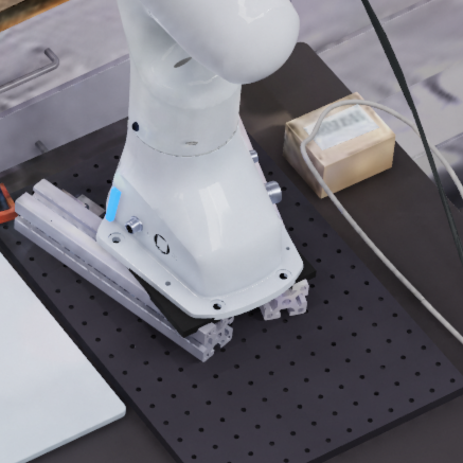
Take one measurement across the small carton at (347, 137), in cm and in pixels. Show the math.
Physical span ≈ 8.1 cm
Endpoints: (333, 109), (368, 177)
Span in pixels = √((368 − 333)² + (177 − 109)²) = 76 px
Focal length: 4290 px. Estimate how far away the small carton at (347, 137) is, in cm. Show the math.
Distance from the camera = focal length × physical span / span in pixels = 4290 × 8.1 / 76 = 457.2 cm
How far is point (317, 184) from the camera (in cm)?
449.2
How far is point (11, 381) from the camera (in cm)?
430.9
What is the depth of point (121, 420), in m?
4.296
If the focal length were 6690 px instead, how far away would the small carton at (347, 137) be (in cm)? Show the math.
Distance from the camera = focal length × physical span / span in pixels = 6690 × 8.1 / 76 = 713.0 cm
